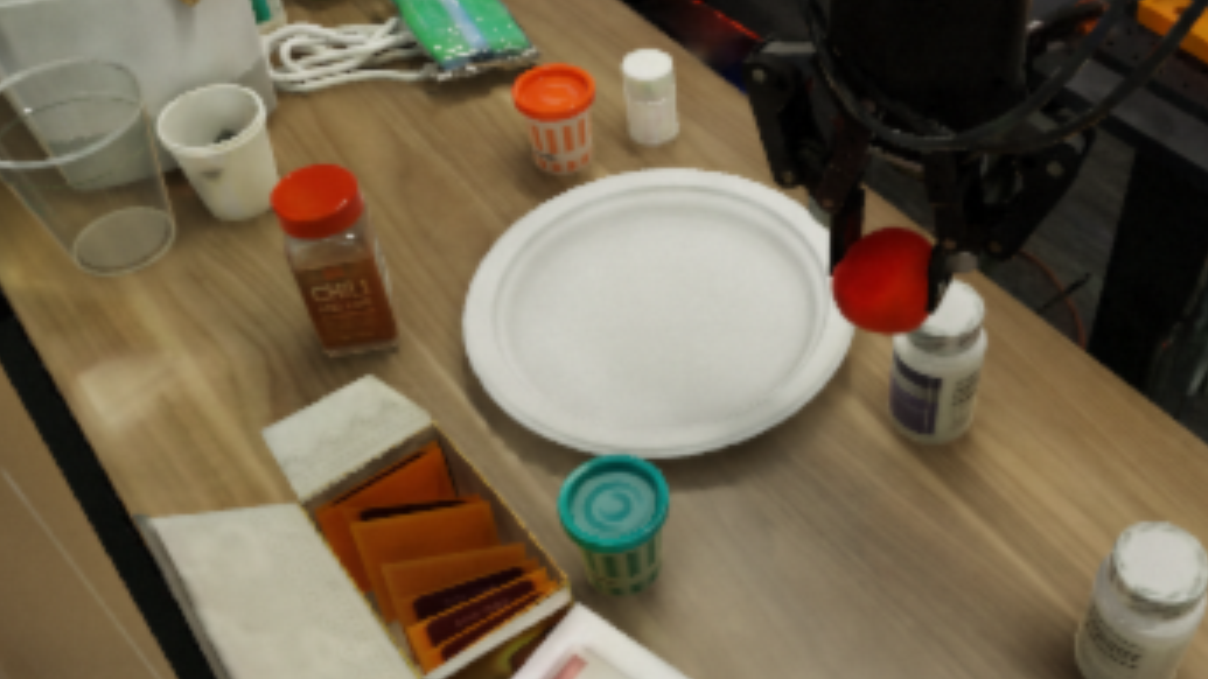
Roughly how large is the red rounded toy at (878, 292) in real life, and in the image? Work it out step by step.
Real span ≈ 4.4 cm
Opposite edges: (877, 332), (882, 228)
Span in the image = √((882 − 877)² + (332 − 228)²) = 104 px
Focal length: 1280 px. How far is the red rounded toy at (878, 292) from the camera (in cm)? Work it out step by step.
Depth = focal length × real span ÷ span in the image = 1280 × 4.4 ÷ 104 = 54.2 cm
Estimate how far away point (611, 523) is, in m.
0.58
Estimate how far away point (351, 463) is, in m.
0.57
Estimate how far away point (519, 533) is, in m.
0.56
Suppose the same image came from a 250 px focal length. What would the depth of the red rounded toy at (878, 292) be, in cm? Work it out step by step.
Depth = focal length × real span ÷ span in the image = 250 × 4.4 ÷ 104 = 10.6 cm
